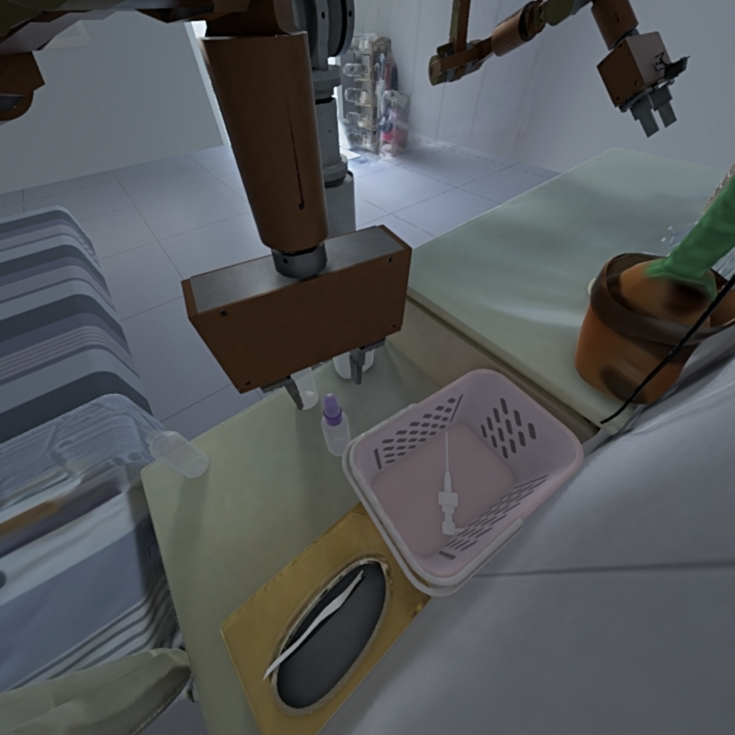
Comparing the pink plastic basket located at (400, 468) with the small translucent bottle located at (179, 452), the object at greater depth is the pink plastic basket.
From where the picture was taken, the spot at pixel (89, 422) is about 59 cm away.
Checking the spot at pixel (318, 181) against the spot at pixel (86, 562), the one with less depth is the spot at pixel (318, 181).
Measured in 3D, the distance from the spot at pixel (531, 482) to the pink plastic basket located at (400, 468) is 17 cm.
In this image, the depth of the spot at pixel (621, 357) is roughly 28 cm.
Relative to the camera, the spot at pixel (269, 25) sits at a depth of 11 cm.
